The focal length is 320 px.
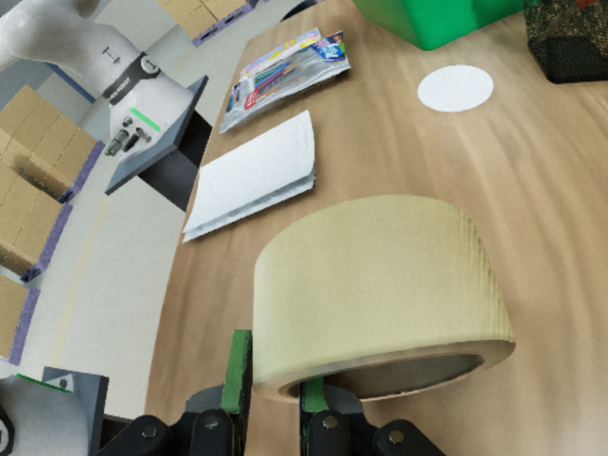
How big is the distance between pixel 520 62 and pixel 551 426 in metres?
0.295

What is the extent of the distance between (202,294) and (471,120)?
0.276 metres

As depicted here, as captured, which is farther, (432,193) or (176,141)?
(176,141)

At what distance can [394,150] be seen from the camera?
0.254 metres

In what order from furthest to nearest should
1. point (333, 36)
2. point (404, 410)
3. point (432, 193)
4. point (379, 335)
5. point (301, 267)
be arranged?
point (333, 36)
point (432, 193)
point (404, 410)
point (301, 267)
point (379, 335)

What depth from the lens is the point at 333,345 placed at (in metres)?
0.077

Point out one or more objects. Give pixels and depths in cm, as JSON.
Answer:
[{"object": "large pen pack", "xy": [271, 83], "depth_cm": 39.2}, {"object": "black mesh pen holder", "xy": [588, 76], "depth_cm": 17.7}, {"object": "yellowish tape roll", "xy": [351, 327], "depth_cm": 7.7}, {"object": "white round disc", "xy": [458, 84], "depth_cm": 25.4}]

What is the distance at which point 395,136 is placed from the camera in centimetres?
26.1

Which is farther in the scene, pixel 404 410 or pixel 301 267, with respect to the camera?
pixel 404 410

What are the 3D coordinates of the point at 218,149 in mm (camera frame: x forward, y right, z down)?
(414, -113, -106)

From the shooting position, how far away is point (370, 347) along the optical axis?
7.3cm

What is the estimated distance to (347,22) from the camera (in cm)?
44.8

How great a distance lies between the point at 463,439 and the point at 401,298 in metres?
0.115

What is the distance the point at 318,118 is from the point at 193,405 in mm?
304

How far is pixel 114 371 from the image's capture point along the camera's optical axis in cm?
144.9

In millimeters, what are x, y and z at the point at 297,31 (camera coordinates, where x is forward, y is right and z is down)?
(530, -7, -368)

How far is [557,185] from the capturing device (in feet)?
0.545

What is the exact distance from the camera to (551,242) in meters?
0.153
